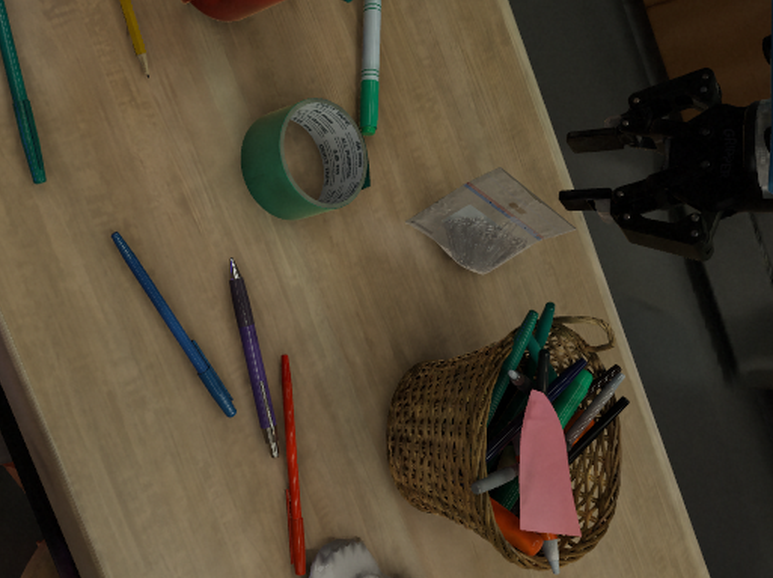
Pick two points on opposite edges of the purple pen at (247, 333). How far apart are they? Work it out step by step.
True size ~ 14.3 cm
Opposite edges: (231, 257), (275, 457)
Size in the image = sqrt((275 - 231)**2 + (457 - 257)**2) = 205 px
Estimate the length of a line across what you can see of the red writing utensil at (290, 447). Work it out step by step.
True size ~ 15.2 cm
Opposite edges: (284, 354), (300, 574)
Size in the image = sqrt((300 - 284)**2 + (574 - 354)**2) = 221 px
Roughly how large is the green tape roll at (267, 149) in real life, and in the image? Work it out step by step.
True size ~ 9.5 cm
Opposite edges: (244, 179), (364, 139)
Size in the image = sqrt((364 - 244)**2 + (179 - 139)**2) = 126 px
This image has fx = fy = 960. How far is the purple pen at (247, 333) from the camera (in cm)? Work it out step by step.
Distance from the camera = focal length * true size / size in the image = 960 * 14.3 / 205 = 67.0 cm
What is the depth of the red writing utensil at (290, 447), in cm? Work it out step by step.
Distance from the camera = focal length * true size / size in the image = 960 * 15.2 / 221 = 66.0 cm
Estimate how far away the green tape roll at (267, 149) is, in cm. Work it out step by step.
Distance from the camera = focal length * true size / size in the image = 960 * 9.5 / 126 = 72.4 cm
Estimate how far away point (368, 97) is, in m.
0.781
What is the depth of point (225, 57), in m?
0.713
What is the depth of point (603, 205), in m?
0.674
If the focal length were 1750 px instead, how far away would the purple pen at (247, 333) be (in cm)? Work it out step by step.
Distance from the camera = focal length * true size / size in the image = 1750 * 14.3 / 205 = 122.1 cm
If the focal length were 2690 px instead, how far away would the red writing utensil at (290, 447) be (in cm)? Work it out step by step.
Distance from the camera = focal length * true size / size in the image = 2690 * 15.2 / 221 = 185.0 cm
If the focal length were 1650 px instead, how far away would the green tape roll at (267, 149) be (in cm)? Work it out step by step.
Distance from the camera = focal length * true size / size in the image = 1650 * 9.5 / 126 = 124.4 cm
